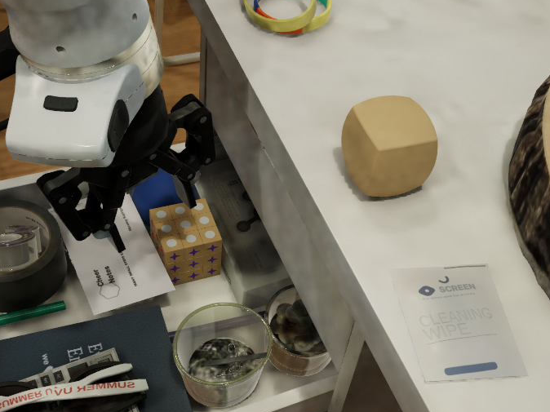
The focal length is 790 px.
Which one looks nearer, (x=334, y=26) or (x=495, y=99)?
(x=495, y=99)

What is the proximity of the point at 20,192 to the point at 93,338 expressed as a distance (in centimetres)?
17.4

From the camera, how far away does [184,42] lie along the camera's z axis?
6.085ft

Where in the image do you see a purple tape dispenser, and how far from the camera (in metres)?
(16, 249), 0.716 metres

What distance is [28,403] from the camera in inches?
24.39

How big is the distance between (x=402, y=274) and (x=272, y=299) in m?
0.240

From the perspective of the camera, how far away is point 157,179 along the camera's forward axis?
79.1 cm

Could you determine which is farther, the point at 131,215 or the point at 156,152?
the point at 131,215

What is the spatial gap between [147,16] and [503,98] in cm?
29.4

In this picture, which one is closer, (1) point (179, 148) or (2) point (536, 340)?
(2) point (536, 340)

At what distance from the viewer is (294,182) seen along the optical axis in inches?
22.23

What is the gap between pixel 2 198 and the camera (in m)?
0.778

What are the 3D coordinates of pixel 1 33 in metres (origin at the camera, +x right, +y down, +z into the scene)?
(-0.202, -0.127, 0.602)

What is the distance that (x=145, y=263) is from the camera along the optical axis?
757 mm

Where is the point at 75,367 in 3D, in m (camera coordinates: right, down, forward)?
(-0.167, 0.136, 0.670)

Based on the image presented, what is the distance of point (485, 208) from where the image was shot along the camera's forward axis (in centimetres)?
54.7

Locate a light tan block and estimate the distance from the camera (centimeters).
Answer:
(378, 161), 50.8 centimeters

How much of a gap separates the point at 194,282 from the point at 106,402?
17.6cm

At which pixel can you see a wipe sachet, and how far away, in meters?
(445, 338), 0.467 meters

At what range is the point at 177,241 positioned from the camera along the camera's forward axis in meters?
0.749
